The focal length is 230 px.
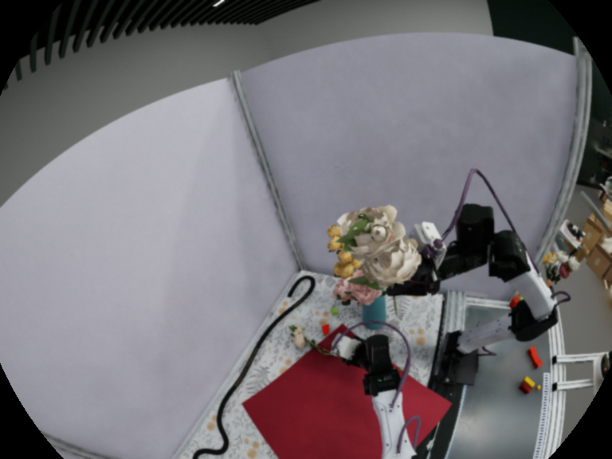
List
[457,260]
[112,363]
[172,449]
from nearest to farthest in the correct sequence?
[457,260]
[112,363]
[172,449]

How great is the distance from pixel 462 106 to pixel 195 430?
140.5 cm

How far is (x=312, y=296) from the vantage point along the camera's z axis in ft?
3.369

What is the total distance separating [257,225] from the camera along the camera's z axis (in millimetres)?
896

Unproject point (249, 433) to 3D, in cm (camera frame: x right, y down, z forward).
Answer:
(-20.0, 72.7, 57.3)

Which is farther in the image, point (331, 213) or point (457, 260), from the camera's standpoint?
point (331, 213)

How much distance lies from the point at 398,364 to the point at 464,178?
65.8 cm

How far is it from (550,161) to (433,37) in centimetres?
46.3

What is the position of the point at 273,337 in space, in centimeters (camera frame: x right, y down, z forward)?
(-13.7, 45.9, 89.9)

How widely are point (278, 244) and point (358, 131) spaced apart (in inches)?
24.06

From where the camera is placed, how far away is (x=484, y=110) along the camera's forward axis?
0.405 m

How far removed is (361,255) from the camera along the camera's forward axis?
0.979 feet

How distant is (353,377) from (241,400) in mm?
433

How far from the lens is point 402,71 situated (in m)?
0.454

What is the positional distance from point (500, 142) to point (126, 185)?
0.967 metres

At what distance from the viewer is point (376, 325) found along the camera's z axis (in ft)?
2.591

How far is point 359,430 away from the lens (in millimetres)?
525

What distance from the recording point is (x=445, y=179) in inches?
23.06

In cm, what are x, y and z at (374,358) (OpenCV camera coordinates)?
(15.9, 30.2, 46.2)

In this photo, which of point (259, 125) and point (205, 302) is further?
point (259, 125)

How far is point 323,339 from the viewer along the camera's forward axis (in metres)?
0.839

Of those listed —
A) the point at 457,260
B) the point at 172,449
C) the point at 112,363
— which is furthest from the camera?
the point at 172,449

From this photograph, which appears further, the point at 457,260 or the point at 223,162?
the point at 223,162
